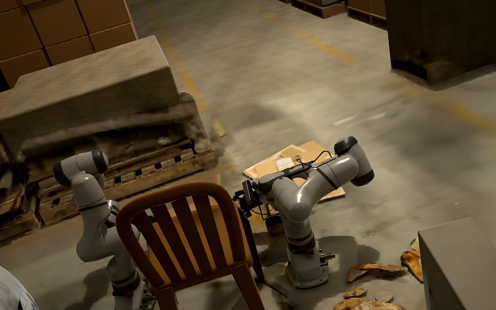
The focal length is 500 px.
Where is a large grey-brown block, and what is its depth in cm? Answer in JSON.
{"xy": [117, 117], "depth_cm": 297.8}
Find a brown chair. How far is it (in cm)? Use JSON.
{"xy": [220, 225], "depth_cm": 181.5}
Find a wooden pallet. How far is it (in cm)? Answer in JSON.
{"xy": [200, 163], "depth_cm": 313.1}
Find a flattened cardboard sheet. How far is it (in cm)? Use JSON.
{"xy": [289, 152], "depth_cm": 305.6}
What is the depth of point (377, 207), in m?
2.396
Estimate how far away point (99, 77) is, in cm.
308.2
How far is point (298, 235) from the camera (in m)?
2.028
